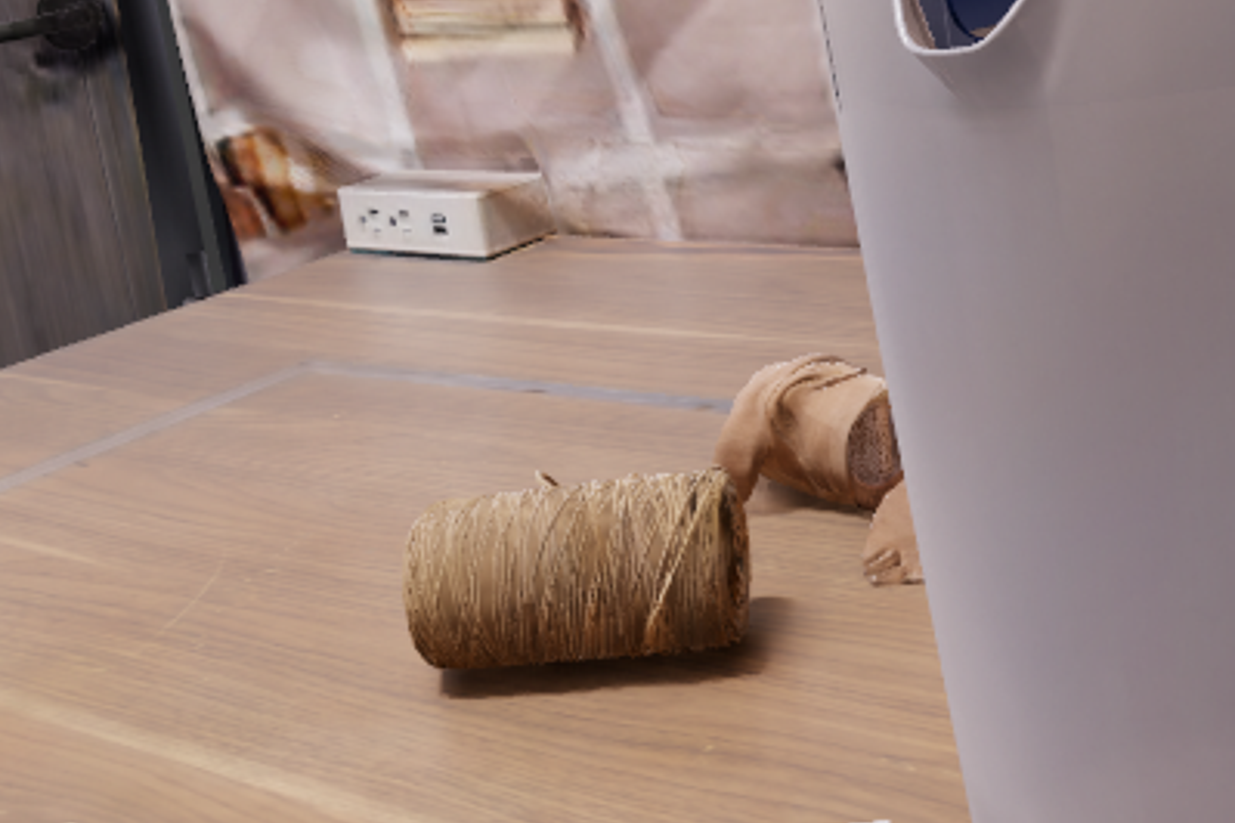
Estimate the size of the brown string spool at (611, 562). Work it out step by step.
Actual span: about 12.0 cm
Edges: (402, 577), (748, 553)
Apparent span = sqrt((748 - 402)^2 + (577 - 553)^2) = 347 px
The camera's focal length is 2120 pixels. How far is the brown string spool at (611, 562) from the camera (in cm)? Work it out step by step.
Depth = focal length * actual span / apparent span = 2120 * 12.0 / 347 = 73.3 cm
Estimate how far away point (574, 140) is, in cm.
138.4
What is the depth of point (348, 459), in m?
1.017
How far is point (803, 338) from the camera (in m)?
1.115
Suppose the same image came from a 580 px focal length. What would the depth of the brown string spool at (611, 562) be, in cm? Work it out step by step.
Depth = focal length * actual span / apparent span = 580 * 12.0 / 347 = 20.1 cm
